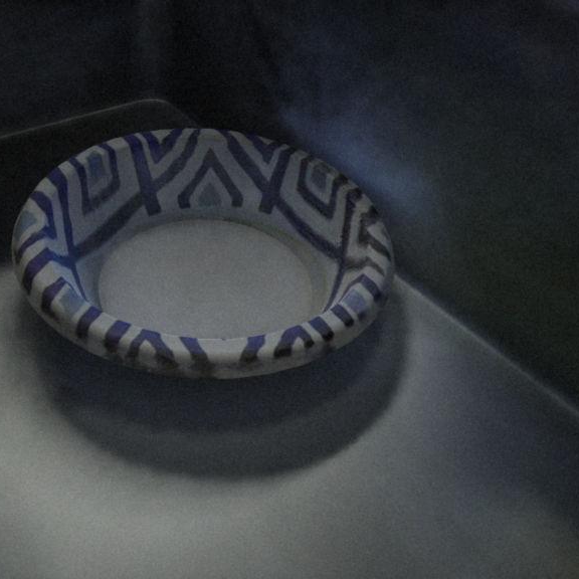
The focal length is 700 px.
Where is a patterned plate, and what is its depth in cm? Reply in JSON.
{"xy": [207, 292], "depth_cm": 30.6}
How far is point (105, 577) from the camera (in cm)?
21.1
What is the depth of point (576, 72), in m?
0.238
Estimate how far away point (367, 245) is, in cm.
29.3
